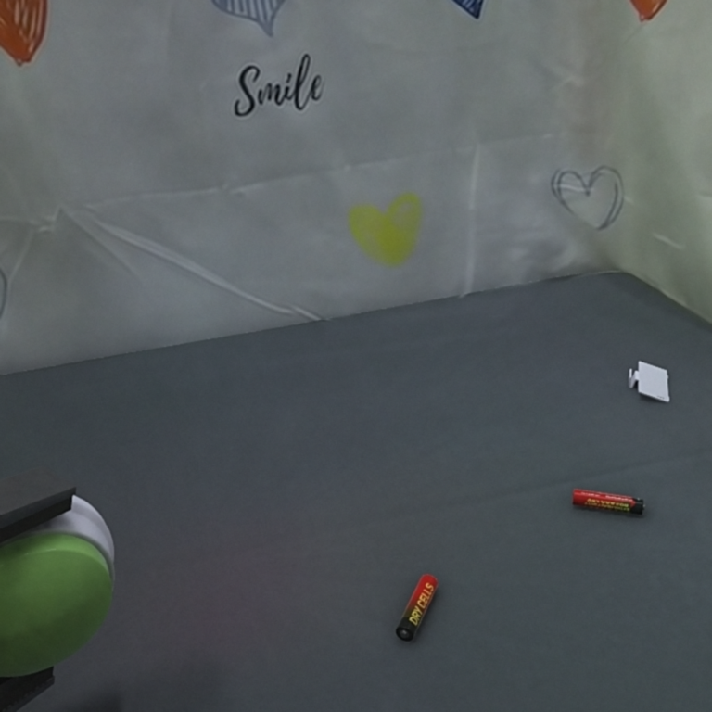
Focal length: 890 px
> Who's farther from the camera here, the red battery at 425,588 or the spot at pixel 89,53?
spot at pixel 89,53
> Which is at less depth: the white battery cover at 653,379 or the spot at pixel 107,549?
spot at pixel 107,549
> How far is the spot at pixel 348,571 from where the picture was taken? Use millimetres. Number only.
527
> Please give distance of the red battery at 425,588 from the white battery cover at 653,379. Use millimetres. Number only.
302
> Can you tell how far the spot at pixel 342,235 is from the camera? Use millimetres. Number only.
821
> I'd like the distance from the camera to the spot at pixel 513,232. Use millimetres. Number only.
885
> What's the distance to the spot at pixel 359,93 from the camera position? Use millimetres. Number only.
781
